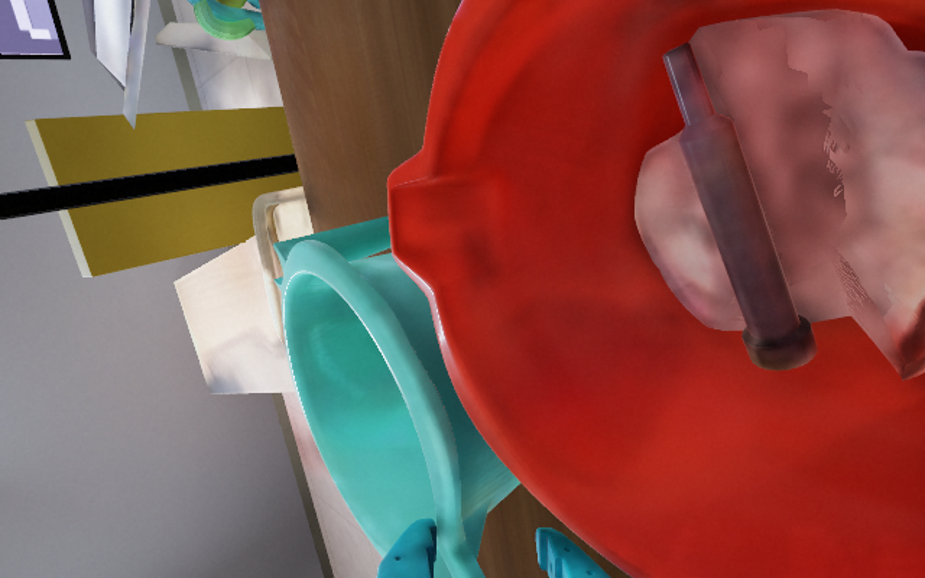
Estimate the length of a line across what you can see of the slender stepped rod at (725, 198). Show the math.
Physical size ≈ 8.5 cm
Opposite edges: (668, 50), (791, 369)
Size in the image = √((791 − 668)² + (369 − 50)²) = 342 px
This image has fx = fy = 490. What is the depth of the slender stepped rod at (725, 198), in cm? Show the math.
Depth = focal length × physical size / size in the image = 490 × 8.5 / 342 = 12.2 cm
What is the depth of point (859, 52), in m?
0.110
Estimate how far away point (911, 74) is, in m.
0.106
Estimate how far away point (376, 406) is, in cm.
24.1
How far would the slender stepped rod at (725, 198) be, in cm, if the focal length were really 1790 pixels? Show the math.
Depth = focal length × physical size / size in the image = 1790 × 8.5 / 342 = 44.5 cm
